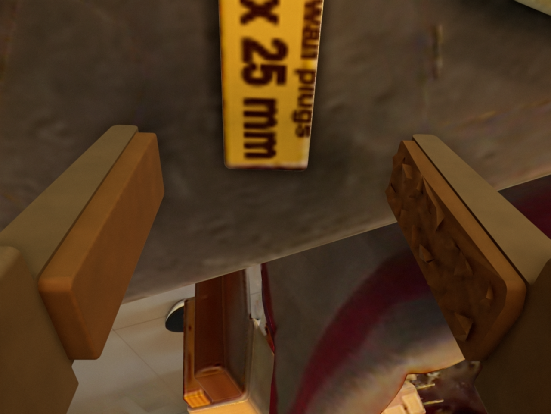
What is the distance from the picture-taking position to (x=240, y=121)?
7.3cm

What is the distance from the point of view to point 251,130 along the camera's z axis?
7.4cm

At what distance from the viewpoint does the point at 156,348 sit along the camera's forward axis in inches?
53.41

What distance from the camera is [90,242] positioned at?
39 mm

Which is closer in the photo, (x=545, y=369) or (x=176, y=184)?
(x=545, y=369)

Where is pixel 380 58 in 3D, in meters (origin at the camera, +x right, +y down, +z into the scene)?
(0.021, -0.029, 0.075)

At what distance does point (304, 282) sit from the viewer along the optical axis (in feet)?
0.849

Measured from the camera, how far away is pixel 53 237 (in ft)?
0.129

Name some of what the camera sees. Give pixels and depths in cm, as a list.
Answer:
- small yellow block (274, 68): 6.7 cm

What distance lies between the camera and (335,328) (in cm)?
19.1

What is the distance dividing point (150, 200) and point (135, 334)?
4.587 ft

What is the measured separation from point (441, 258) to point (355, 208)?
46mm

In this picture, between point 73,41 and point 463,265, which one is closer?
point 463,265

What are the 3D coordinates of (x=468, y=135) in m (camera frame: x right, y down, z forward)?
(0.043, -0.016, 0.085)

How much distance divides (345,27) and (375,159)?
0.030 metres

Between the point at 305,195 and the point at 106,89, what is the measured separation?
49mm

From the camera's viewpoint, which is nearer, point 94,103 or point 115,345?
point 94,103

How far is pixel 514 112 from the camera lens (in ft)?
0.269
